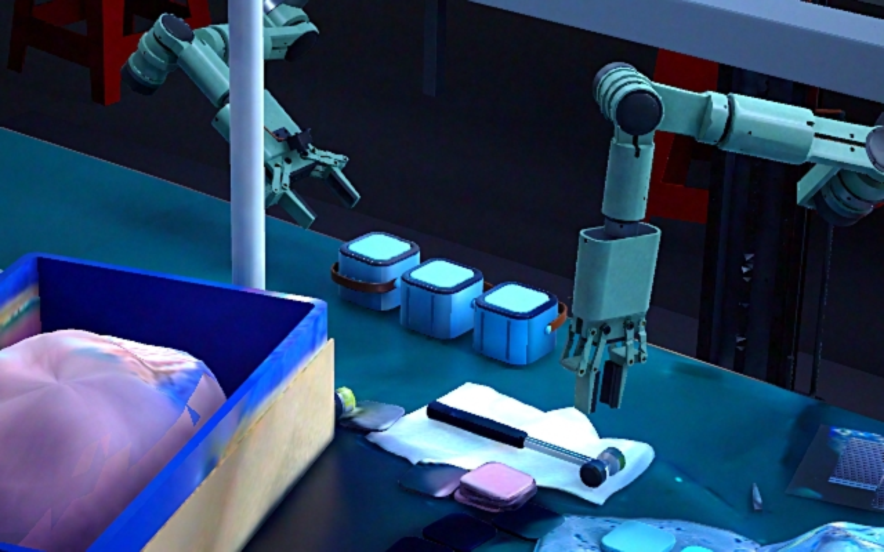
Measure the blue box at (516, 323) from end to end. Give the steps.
Real span ≈ 11.0 cm
Endpoints: (473, 309), (556, 337)
Span in the image = √((556 − 473)² + (337 − 309)²) = 88 px
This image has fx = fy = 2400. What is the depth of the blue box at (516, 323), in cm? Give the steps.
Depth = focal length × real span / span in the image = 2400 × 11.0 / 88 = 300.0 cm
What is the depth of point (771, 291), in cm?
355.6
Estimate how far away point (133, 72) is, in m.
3.20
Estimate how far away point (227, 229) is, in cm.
331.0
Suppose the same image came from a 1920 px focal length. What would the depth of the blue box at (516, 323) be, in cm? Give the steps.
Depth = focal length × real span / span in the image = 1920 × 11.0 / 88 = 240.0 cm
